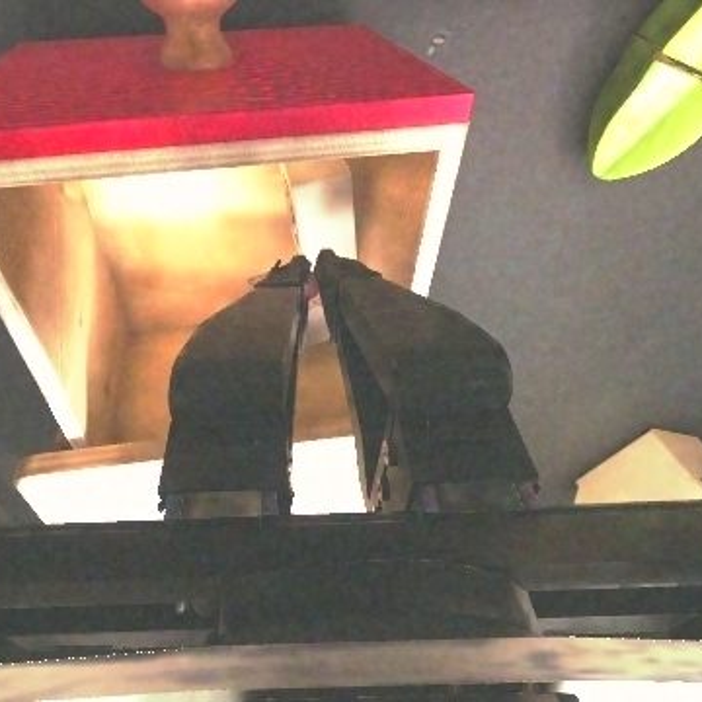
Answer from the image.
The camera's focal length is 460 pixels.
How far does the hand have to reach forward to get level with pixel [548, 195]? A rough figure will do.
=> Looks like 9 cm.
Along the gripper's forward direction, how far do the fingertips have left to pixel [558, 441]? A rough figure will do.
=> It's 10 cm.
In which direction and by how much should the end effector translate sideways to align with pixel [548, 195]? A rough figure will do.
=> 12 cm right, roughly.
